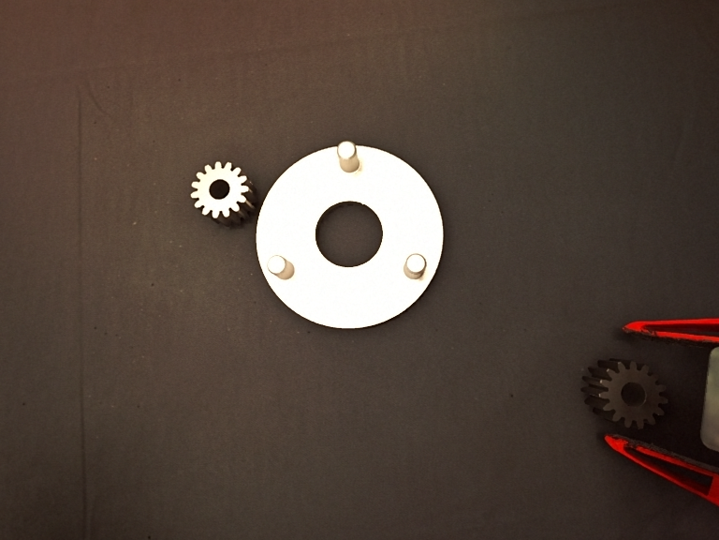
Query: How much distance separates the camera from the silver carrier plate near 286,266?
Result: The silver carrier plate near 286,266 is at a depth of 28.0 centimetres.
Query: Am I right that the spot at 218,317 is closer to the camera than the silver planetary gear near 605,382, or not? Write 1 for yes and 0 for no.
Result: 0
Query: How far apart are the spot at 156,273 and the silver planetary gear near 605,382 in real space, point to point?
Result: Between the spot at 156,273 and the silver planetary gear near 605,382, the distance is 32.3 centimetres.
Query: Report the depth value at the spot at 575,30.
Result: Along the camera's viewing axis, the spot at 575,30 is 33.0 centimetres out.
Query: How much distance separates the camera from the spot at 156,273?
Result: The scene depth at the spot at 156,273 is 31.7 centimetres.
